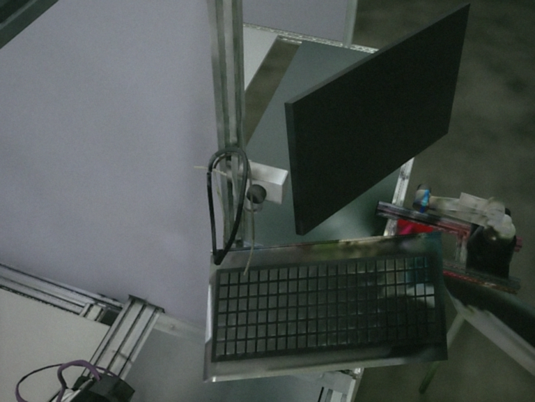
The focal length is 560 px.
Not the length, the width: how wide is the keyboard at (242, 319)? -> It measures about 139mm.
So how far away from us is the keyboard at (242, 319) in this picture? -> Its depth is about 856mm.
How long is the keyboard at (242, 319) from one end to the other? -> around 348mm
